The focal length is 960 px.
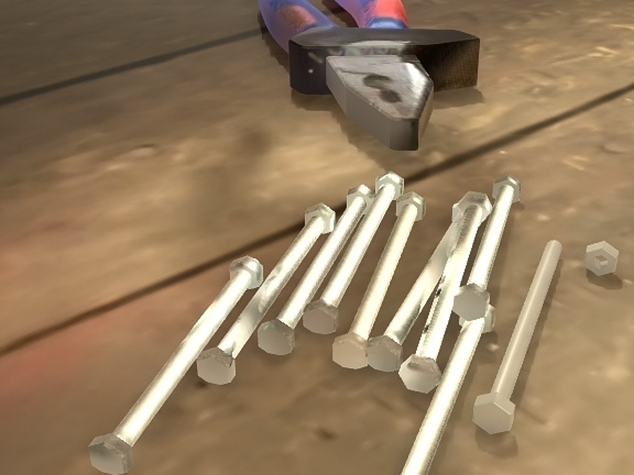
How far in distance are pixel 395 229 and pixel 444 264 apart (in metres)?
0.02

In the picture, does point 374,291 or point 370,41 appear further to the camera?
point 370,41

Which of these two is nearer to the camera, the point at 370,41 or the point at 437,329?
the point at 437,329

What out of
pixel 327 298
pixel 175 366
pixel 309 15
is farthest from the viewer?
pixel 309 15

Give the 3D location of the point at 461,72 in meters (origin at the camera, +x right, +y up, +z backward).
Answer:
(0.058, 0.067, -0.387)

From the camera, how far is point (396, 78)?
1.176 ft

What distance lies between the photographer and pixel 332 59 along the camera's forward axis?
375mm

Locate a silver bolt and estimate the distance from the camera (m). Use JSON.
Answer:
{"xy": [390, 360], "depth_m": 0.238}

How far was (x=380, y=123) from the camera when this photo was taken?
1.104 ft

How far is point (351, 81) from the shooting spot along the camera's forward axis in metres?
0.36

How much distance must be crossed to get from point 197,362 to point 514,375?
77mm

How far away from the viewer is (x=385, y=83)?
355mm

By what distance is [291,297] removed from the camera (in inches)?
10.21

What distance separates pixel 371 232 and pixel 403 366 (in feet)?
0.21

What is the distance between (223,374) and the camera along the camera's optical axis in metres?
0.23

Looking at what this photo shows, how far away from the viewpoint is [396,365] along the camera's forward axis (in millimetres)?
239

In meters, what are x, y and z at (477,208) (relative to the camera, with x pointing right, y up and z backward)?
(0.048, 0.009, -0.286)

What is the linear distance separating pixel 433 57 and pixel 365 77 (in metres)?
0.04
